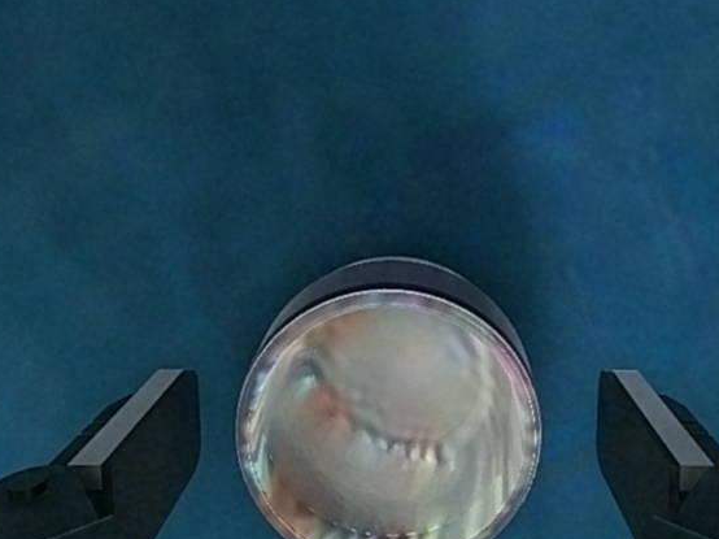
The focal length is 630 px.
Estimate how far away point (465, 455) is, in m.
0.152
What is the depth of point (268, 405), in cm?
13.8
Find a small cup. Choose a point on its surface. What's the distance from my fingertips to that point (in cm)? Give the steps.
Where the fingertips would meet: at (398, 400), depth ≈ 13.8 cm
Small cup: at (366, 472), depth ≈ 15.4 cm
Ahead = object depth - fingertip depth = 15.4 - 13.8 = 1.6 cm
Right of the fingertips ≈ -0.8 cm
Down from the fingertips ≈ 2.3 cm
Straight-line distance = sqrt(ahead^2 + right^2 + down^2) = sqrt(1.6^2 + (-0.8)^2 + 2.3^2) = 2.9 cm
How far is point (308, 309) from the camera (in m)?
0.122
